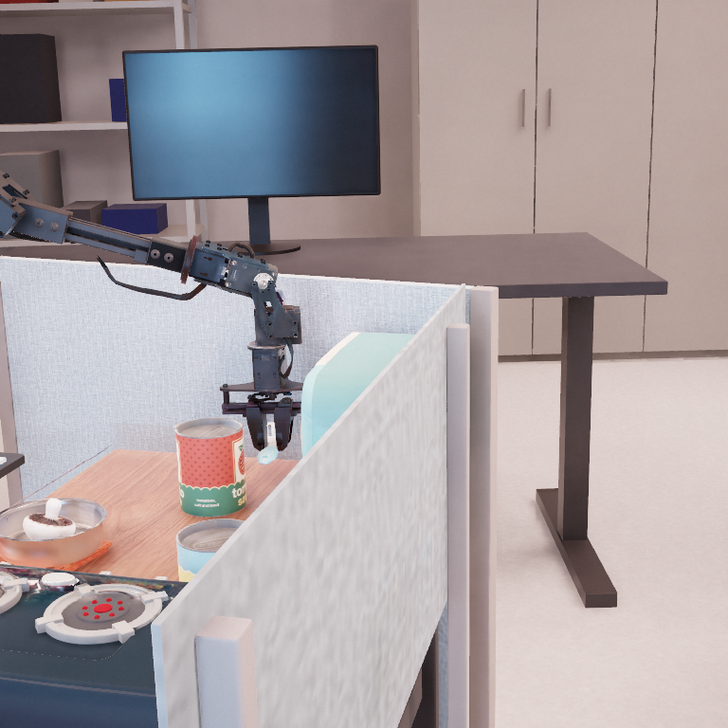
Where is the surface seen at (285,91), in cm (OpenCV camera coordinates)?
(-18.4, -64.3, 261.1)

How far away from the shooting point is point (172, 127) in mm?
2627

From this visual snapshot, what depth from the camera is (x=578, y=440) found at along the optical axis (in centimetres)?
262.8

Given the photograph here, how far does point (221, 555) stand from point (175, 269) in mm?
613

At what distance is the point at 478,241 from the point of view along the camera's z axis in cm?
279.8

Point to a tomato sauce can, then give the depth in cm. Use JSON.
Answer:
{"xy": [211, 496], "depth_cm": 106.4}

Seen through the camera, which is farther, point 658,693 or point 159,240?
point 658,693

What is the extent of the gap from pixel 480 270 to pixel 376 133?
497 millimetres

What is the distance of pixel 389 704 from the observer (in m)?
0.854

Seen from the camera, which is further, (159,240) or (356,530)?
(159,240)

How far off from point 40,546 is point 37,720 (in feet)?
0.839

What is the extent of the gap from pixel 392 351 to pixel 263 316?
0.428 feet

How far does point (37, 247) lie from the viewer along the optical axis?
286.1 cm

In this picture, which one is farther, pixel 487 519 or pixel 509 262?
pixel 509 262

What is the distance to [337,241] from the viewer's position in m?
2.856

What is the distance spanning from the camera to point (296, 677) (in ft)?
2.003

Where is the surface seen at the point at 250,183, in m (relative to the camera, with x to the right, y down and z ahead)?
(-0.272, -0.434, 2.662)

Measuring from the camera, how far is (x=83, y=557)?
0.958 metres
